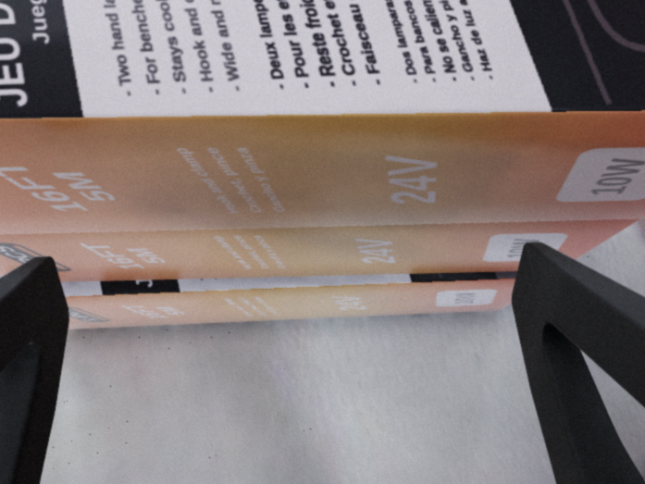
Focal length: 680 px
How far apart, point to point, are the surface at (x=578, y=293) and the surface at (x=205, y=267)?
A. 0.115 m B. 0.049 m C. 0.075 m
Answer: A
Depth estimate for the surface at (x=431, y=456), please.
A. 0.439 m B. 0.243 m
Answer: B
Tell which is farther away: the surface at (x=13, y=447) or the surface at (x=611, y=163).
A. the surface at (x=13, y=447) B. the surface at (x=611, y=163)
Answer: B
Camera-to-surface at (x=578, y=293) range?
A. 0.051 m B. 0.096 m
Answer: B
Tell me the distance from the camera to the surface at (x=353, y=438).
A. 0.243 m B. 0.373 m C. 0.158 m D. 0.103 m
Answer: A
